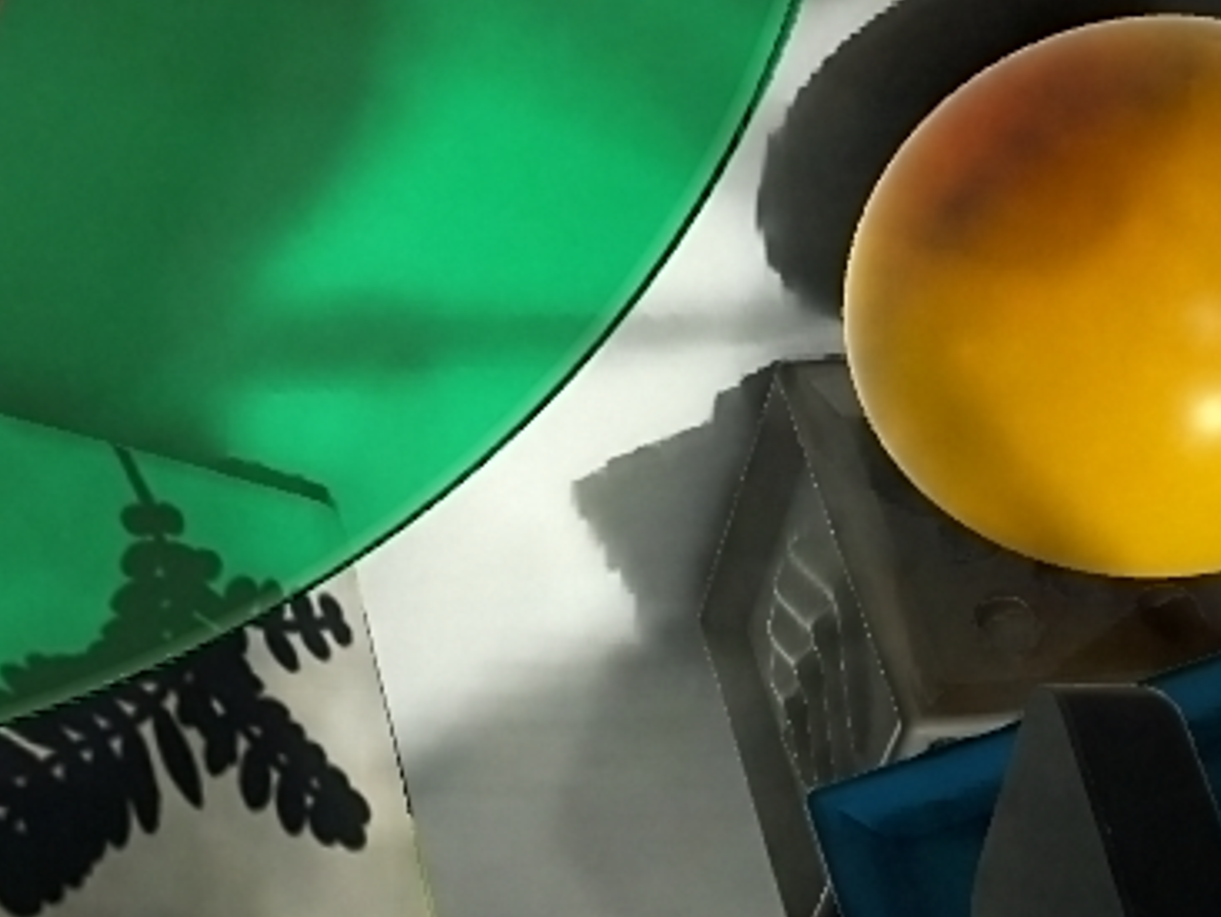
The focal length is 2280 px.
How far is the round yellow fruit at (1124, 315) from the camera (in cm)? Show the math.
True span ≈ 5.5 cm
Opposite edges: (1124, 16), (1124, 576)
Span in pixels = 576 − 16 = 560 px
Depth = focal length × true span / span in pixels = 2280 × 5.5 / 560 = 22.4 cm
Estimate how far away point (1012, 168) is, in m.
0.22
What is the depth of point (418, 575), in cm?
30.1
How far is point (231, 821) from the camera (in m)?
0.24
